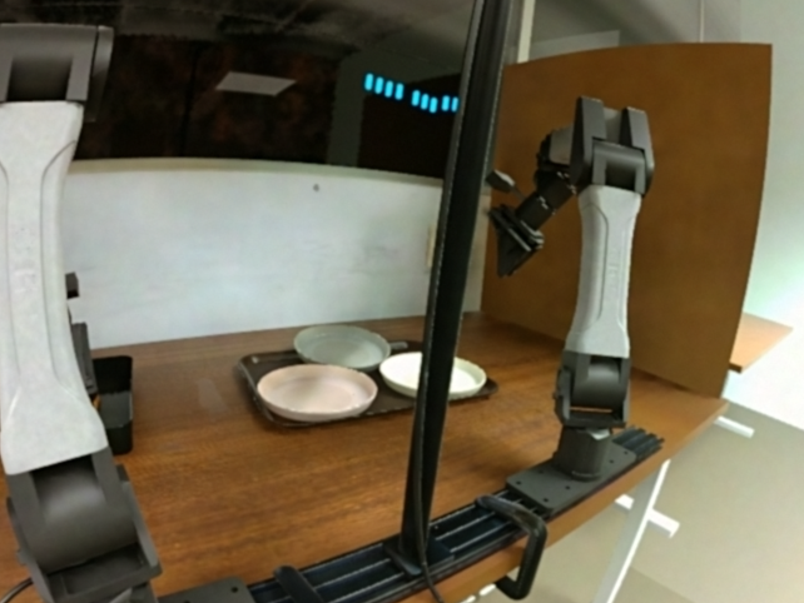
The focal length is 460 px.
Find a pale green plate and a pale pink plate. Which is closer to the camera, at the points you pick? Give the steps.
Pale green plate: at (345, 350), depth ≈ 86.5 cm
Pale pink plate: at (352, 395), depth ≈ 70.1 cm
Compare the depths: 70.1 < 86.5
Closer to the camera: pale pink plate
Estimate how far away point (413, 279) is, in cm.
123.3
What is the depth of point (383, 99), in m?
1.03
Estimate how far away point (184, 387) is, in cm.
64.6
